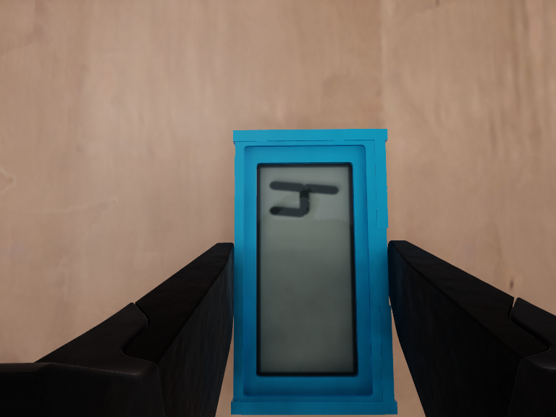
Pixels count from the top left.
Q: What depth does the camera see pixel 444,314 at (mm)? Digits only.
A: 79
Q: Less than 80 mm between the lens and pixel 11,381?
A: Yes
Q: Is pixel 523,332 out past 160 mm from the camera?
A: No
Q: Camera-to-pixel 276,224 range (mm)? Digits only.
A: 108
